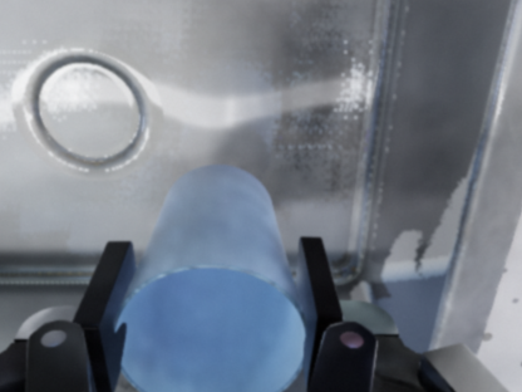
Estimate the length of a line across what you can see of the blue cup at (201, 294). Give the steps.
Actual size: about 4.4 cm
Edge pixels: (114, 320), (289, 269)
Size in the image = sqrt((289 - 114)^2 + (320 - 269)^2) = 182 px
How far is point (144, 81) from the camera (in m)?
0.188
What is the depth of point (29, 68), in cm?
18.6
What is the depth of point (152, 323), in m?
0.155
